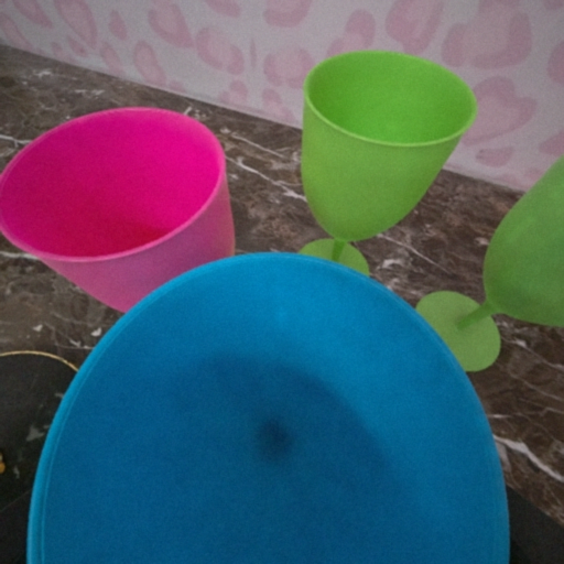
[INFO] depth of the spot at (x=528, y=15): 0.258m.
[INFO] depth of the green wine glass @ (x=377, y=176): 0.133m.
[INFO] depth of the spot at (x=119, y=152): 0.139m.
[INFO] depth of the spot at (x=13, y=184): 0.107m.
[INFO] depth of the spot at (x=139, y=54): 0.446m.
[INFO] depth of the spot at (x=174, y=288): 0.068m.
